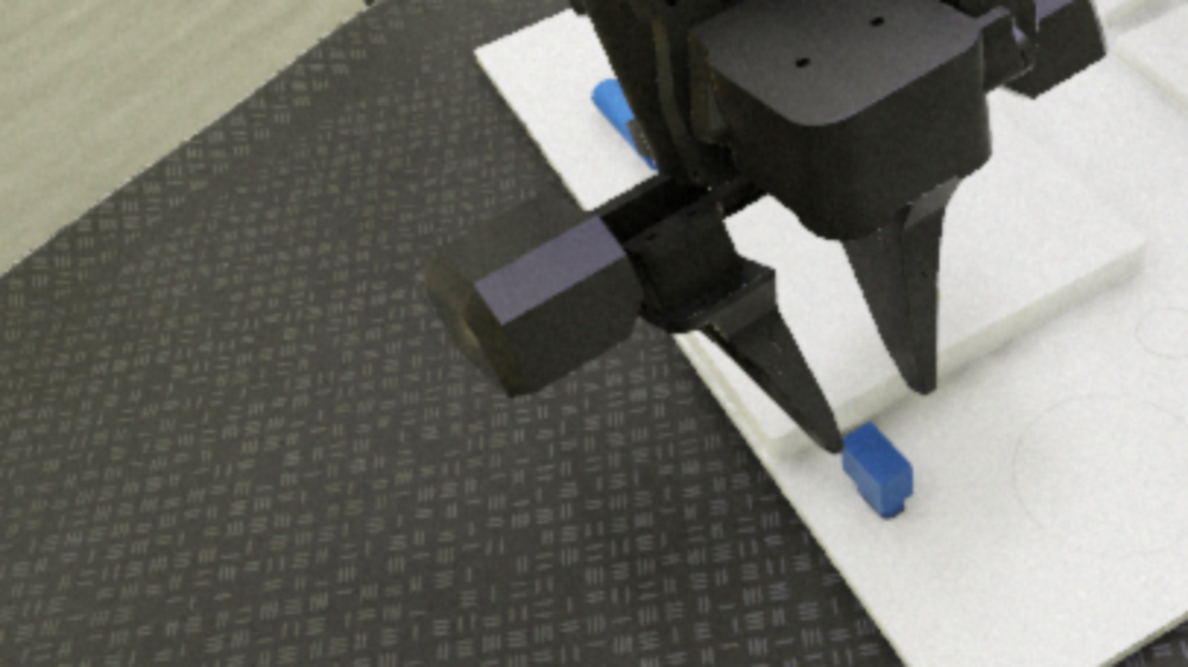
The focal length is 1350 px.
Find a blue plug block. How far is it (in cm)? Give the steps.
Position in the image: (864, 449)
Edge pixels: (848, 436), (904, 500)
Apparent size = sqrt((904 - 848)^2 + (500 - 436)^2) = 85 px
True size ≈ 2.6 cm
Distance from the camera = focal length * true size / apparent size = 1350 * 2.6 / 85 = 41.3 cm
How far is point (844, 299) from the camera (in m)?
0.47
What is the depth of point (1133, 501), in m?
0.42
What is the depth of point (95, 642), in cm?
43.9
